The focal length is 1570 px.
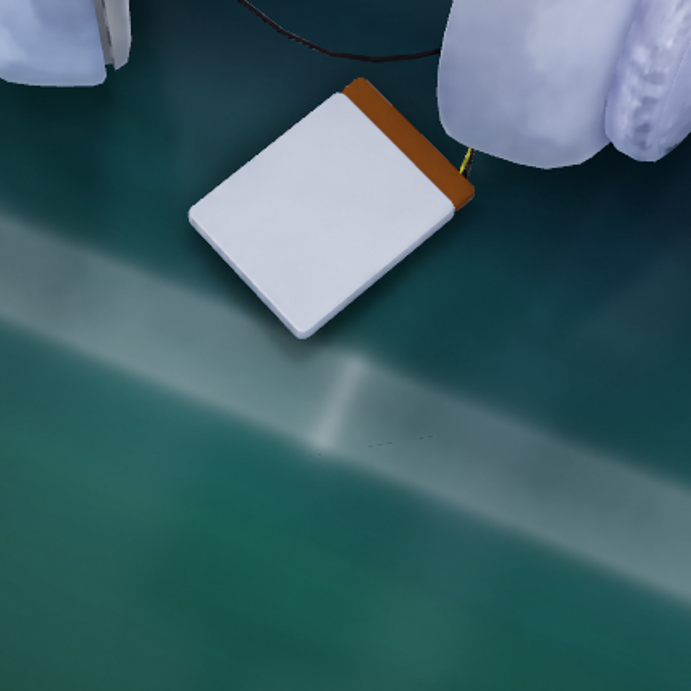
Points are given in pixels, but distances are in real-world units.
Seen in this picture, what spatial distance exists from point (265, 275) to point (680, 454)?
3.03 inches

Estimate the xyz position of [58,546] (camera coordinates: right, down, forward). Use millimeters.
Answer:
(-48, 34, 261)

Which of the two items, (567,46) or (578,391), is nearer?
(567,46)

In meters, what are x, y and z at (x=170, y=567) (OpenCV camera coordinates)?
(-0.029, 0.037, 0.260)

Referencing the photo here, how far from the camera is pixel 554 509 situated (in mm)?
264

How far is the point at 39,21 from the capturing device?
0.232 m

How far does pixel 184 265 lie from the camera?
0.278 meters

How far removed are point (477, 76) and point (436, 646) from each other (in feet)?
0.303

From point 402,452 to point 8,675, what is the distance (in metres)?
0.075

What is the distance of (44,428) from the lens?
267 millimetres

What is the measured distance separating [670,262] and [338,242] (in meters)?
0.059

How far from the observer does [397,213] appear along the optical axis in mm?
276

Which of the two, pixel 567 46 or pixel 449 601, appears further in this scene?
pixel 449 601

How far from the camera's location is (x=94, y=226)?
0.918 feet

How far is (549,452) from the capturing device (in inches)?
10.54

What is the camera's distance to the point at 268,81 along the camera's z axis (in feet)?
0.951

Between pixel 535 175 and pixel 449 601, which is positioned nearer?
pixel 449 601
